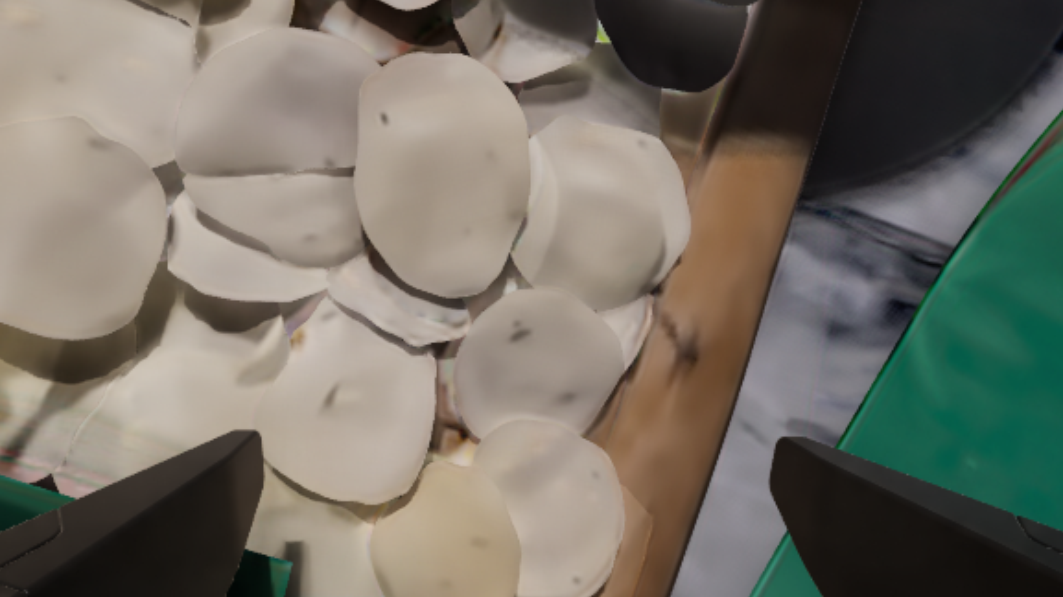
Could you tell me whether the thin off-white disc near (463, 175) would fit into a gap 0.9 inches wide?
=> No.
Estimate the actual length of the thin off-white disc near (463, 175). Use inches. A rough figure will do.
=> 2 inches.
